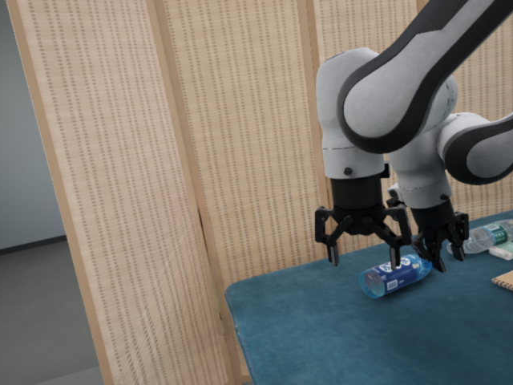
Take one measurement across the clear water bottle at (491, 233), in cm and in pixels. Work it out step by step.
Actual size: about 6.4 cm
Opposite edges: (488, 223), (495, 245)
Size in pixels = sqrt((495 - 488)^2 + (245 - 223)^2) = 23 px
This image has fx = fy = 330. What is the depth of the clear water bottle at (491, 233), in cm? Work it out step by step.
Depth = focal length * actual size / size in pixels = 330 * 6.4 / 23 = 91.8 cm
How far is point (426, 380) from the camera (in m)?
0.569
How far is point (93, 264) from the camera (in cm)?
111.5
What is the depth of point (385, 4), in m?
1.225
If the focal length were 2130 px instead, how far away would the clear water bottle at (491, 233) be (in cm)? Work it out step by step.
Depth = focal length * actual size / size in pixels = 2130 * 6.4 / 23 = 592.7 cm
